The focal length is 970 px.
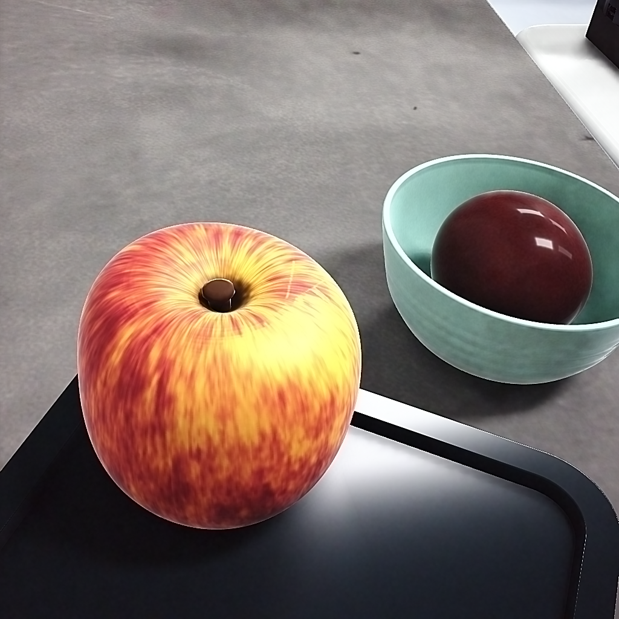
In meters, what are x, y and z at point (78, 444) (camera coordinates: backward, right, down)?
(-0.275, -0.066, 0.038)

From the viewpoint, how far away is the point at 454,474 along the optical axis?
286 millimetres

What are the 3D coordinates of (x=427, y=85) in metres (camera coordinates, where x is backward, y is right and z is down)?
(-0.625, 0.076, -0.145)

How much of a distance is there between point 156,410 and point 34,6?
0.497m

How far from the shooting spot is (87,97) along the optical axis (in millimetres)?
560

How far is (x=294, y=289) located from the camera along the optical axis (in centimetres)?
23.2

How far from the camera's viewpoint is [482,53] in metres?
0.673

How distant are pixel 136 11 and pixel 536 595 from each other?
1.687 ft

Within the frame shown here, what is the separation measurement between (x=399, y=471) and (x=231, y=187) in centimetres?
26.1

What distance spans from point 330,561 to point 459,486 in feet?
0.158

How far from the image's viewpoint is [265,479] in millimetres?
228

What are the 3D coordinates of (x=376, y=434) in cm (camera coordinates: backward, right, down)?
(-29.4, 2.0, 3.8)

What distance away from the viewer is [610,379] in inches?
17.06

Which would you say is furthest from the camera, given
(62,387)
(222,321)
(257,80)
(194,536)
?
(257,80)

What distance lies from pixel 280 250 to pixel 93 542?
9.0 cm

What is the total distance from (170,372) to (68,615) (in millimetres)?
69

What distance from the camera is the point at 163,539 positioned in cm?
25.5

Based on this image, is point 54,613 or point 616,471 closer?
point 54,613

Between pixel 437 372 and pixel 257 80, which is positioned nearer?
pixel 437 372

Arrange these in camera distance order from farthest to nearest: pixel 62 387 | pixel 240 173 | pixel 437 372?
pixel 240 173, pixel 437 372, pixel 62 387

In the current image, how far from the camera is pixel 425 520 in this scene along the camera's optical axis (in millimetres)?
272

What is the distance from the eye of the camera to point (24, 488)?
0.256m

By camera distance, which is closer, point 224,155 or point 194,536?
point 194,536
